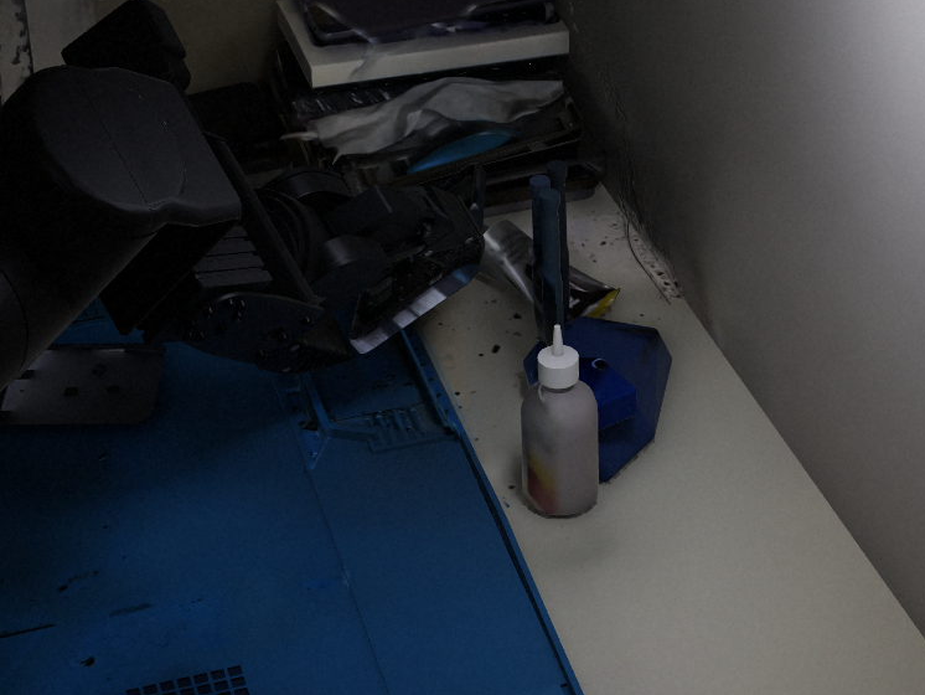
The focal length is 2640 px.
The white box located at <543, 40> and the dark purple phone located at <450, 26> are 0.06 m apart.
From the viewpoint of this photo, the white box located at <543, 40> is 1.57 m away.
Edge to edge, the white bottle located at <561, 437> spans 0.04 m.
